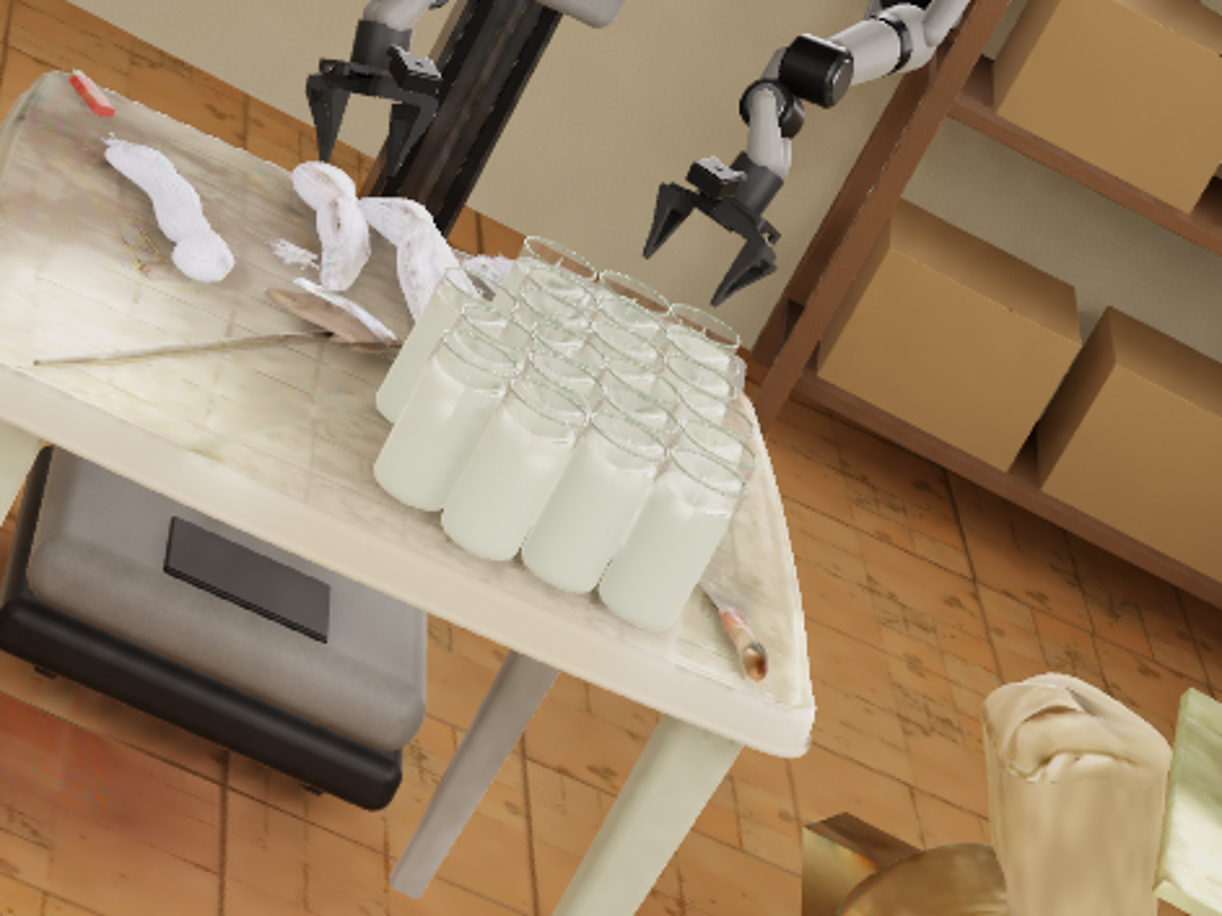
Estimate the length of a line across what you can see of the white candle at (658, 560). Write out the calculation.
True size ~ 16.8 cm
Edges: (625, 619), (717, 459)
Apparent size = sqrt((717 - 625)**2 + (619 - 459)**2) = 185 px
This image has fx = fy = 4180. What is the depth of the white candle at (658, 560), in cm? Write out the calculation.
Depth = focal length * true size / apparent size = 4180 * 16.8 / 185 = 379.6 cm
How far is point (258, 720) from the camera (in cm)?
463.2
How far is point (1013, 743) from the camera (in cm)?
467.7
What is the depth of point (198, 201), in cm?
411.6
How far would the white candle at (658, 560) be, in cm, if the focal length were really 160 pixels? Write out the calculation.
Depth = focal length * true size / apparent size = 160 * 16.8 / 185 = 14.5 cm
